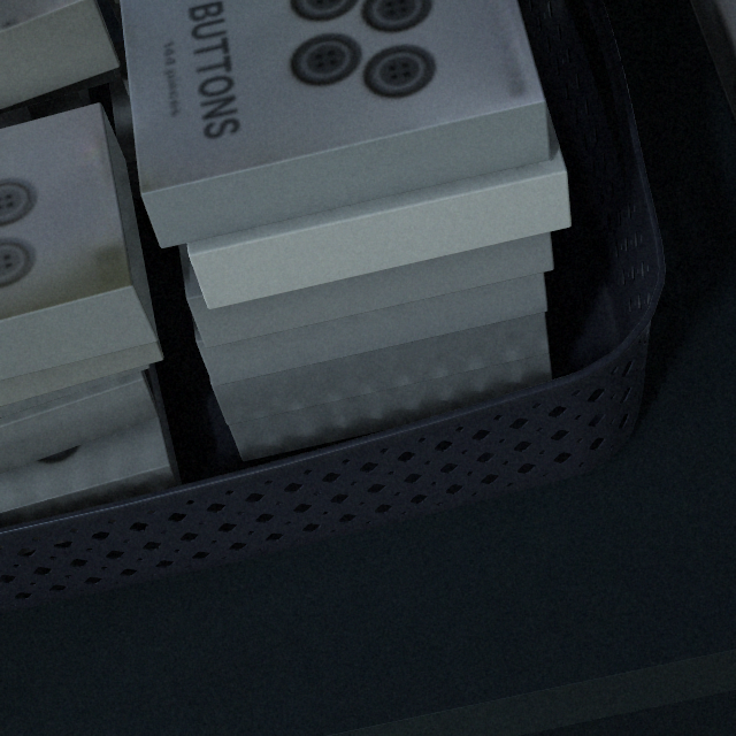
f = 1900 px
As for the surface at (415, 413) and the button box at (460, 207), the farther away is the surface at (415, 413).
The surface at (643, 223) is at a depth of 0.602 m.
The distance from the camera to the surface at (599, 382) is 0.583 m.
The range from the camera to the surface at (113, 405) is 0.621 m.
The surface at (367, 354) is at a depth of 0.612 m.
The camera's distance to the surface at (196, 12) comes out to 0.551 m.
